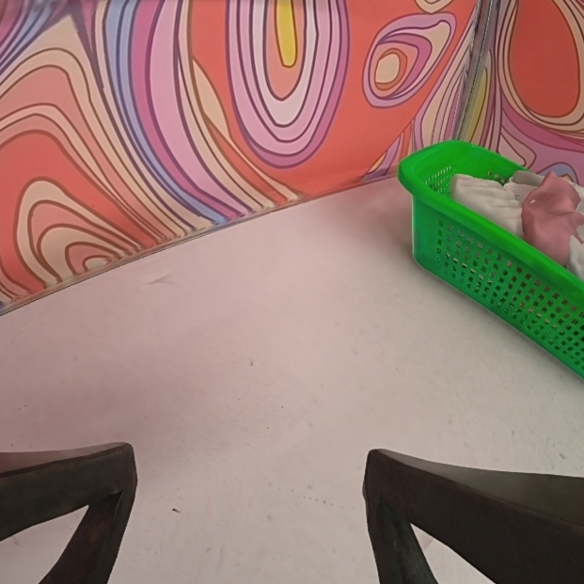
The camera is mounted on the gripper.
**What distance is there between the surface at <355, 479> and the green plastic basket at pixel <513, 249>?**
20.9 cm

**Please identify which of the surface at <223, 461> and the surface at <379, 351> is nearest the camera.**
The surface at <223, 461>

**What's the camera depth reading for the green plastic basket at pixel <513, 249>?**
23.3 cm

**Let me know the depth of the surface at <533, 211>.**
26.7 cm

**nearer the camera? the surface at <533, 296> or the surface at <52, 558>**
The surface at <52, 558>

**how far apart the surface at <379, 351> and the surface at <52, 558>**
28.7 cm

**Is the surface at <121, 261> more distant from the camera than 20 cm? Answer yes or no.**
Yes

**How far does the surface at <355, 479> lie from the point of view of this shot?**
19.8 cm

